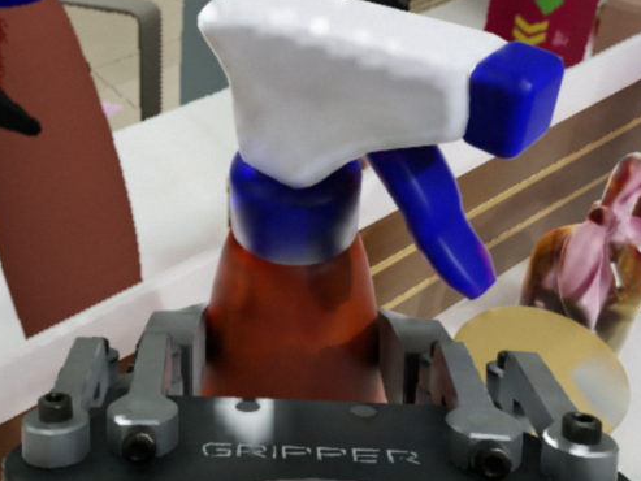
Euclidean distance the spot at 607,261 to the reddish-brown spray bottle at pixel 293,230: 27.8 centimeters
the spot at 485,222 distance to camera: 46.7 centimeters
camera range to the perfume bottle at pixel 587,284: 38.7 centimeters
nearer of the reddish-brown spray bottle at pixel 293,230 and the spot at 607,261: the reddish-brown spray bottle at pixel 293,230
deeper object, the spot at 581,141 vs the spot at 515,467: the spot at 581,141
